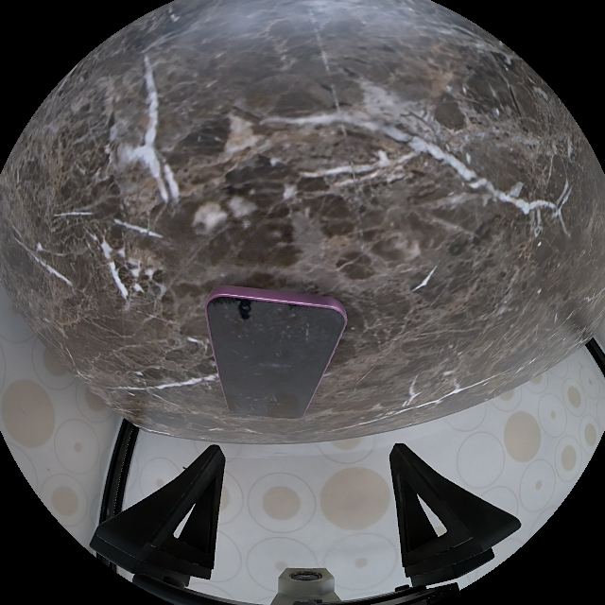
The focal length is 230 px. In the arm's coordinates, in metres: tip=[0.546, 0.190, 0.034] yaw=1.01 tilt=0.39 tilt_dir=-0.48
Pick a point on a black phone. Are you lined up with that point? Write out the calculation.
Black phone: at (283, 355)
Where the gripper would land: (303, 374)
Gap right in the image ≈ -0.012 m
Gap up in the image ≈ 0.022 m
Image right, in the arm's axes = (cos(yaw), sin(yaw)) = (cos(1.01), sin(1.01)) = (0.532, 0.847)
Image up, in the arm's axes = (-sin(yaw), cos(yaw)) = (-0.847, 0.532)
Move = gap right × image right + gap up × image up = -0.012 × (0.532, 0.847) + 0.022 × (-0.847, 0.532) = (-0.025, 0.002) m
New position = tip + move = (0.546, 0.190) + (-0.025, 0.002) = (0.521, 0.192) m
Distance to move = √((-0.025)² + 0.002²) = 0.025 m
Lined up (within 0.02 m)? 0.025 ≥ 0.02, so no
